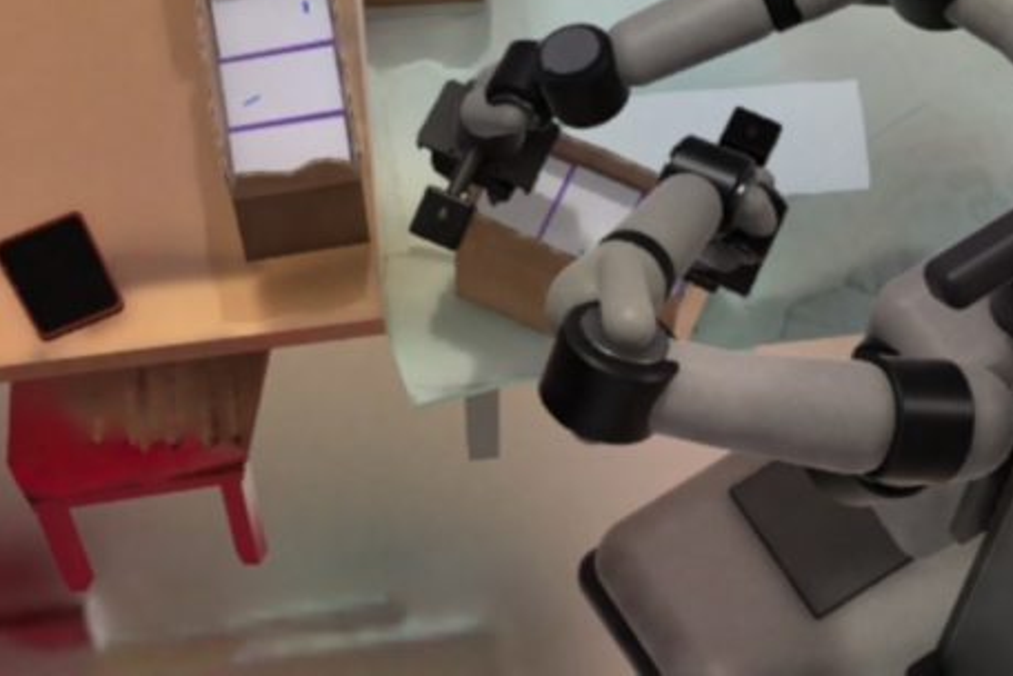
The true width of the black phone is 0.08 metres.
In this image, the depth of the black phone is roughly 3.06 metres.
